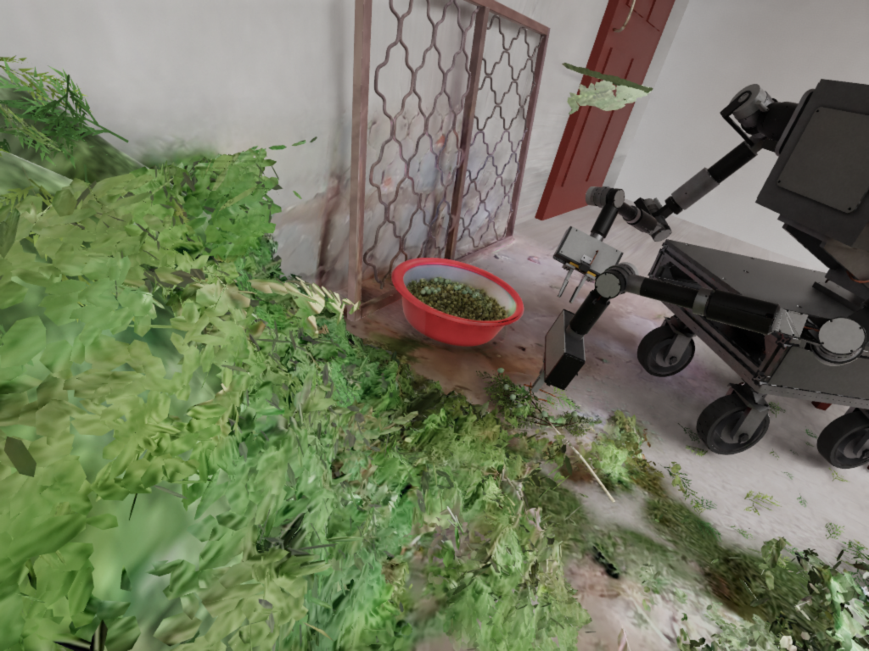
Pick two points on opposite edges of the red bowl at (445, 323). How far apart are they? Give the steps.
Actual span ≈ 33.7 cm
Edges: (392, 282), (513, 322)
Apparent span = √((513 - 392)² + (322 - 282)²) = 127 px
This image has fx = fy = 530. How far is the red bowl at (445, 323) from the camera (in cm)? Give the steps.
Distance = focal length × actual span / apparent span = 530 × 33.7 / 127 = 140.6 cm
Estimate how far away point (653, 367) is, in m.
1.505
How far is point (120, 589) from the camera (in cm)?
48.0
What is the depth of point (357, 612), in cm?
67.8
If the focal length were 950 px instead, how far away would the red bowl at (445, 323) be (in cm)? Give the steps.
Distance = focal length × actual span / apparent span = 950 × 33.7 / 127 = 252.1 cm
